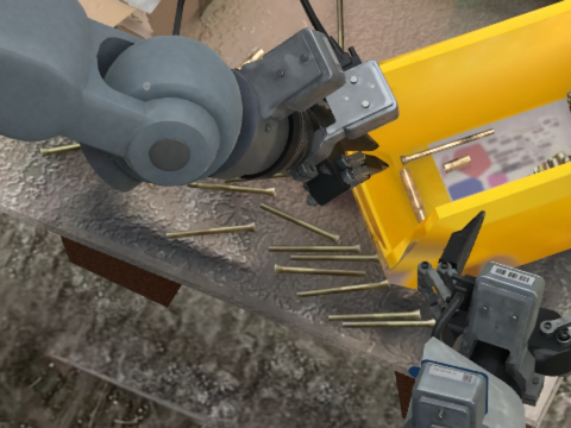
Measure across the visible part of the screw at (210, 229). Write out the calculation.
Actual size ~ 6.9 cm
Edge pixels: (166, 233), (255, 227)
Size in the image = sqrt((255 - 166)**2 + (233 - 227)**2) = 89 px
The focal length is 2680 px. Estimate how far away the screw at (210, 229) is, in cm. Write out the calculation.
Depth = focal length * actual size / size in the image = 2680 * 6.9 / 89 = 207.8 cm
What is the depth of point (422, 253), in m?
1.976
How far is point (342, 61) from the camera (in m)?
1.887
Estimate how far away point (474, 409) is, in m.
1.642
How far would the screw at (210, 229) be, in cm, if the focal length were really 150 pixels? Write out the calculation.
Depth = focal length * actual size / size in the image = 150 * 6.9 / 89 = 11.6 cm
